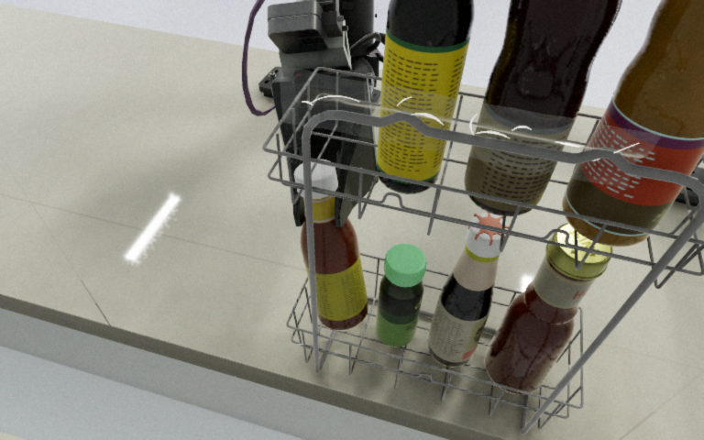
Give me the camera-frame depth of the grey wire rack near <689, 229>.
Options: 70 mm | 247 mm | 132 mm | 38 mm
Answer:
247 mm
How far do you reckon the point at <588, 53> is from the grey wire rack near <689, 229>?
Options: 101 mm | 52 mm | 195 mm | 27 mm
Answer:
101 mm
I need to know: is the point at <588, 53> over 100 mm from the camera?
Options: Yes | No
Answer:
Yes
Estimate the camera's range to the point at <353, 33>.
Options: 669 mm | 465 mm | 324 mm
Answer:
465 mm
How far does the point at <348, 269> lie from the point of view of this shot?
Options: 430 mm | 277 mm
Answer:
430 mm
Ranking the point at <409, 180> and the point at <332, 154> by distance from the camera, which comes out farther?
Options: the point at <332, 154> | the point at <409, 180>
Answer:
the point at <332, 154>
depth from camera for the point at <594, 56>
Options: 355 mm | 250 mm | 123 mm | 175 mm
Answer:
250 mm
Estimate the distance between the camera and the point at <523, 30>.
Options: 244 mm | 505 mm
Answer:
244 mm
